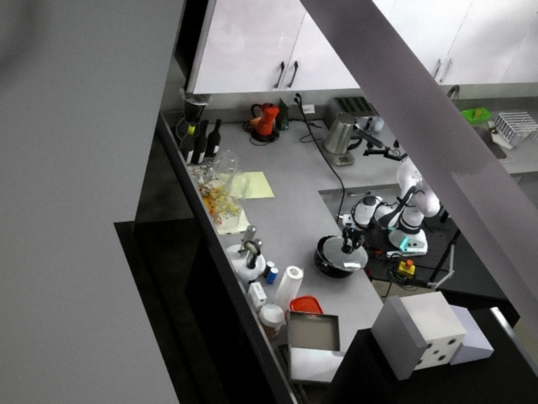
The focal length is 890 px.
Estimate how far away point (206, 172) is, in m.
5.061
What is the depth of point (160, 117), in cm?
518.6
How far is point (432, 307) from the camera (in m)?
3.376
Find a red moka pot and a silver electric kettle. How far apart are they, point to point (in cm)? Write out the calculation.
Red moka pot: pixel (270, 109), depth ≈ 528.4 cm
Silver electric kettle: pixel (340, 135), depth ≈ 537.6 cm
Difference across the image ≈ 44.5 cm
Depth difference = 537.6 - 528.4 = 9.2 cm
Straight-line distance = sqrt(difference across the image^2 + depth difference^2) = sqrt(44.5^2 + 9.2^2) = 45.4 cm
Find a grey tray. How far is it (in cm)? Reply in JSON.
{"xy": [326, 326], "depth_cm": 420.5}
